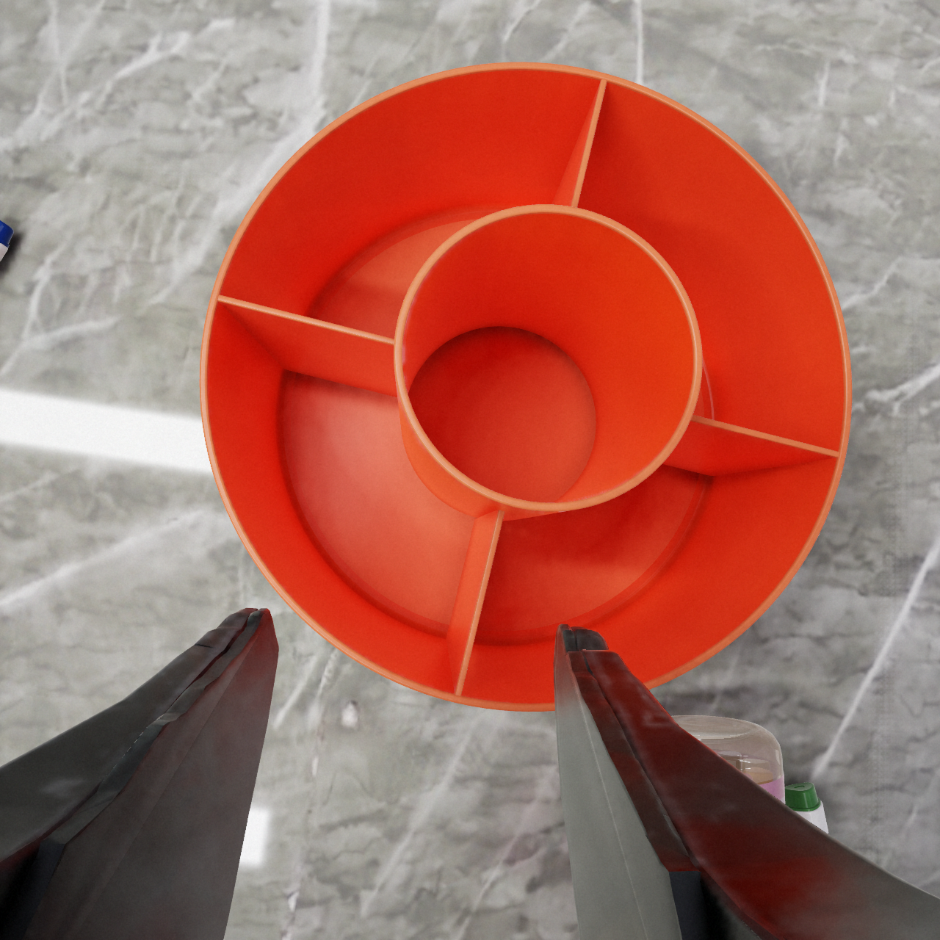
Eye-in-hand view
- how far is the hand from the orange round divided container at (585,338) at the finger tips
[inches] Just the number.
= 5.7
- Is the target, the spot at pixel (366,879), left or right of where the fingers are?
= left
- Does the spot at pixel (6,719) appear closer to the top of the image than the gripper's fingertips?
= no
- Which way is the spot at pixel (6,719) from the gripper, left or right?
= left
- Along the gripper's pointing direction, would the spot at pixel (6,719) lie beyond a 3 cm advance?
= yes
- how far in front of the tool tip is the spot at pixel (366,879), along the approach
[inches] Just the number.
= 0.9
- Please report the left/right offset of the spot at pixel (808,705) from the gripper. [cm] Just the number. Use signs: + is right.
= +12.0
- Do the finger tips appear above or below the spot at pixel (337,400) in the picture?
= below
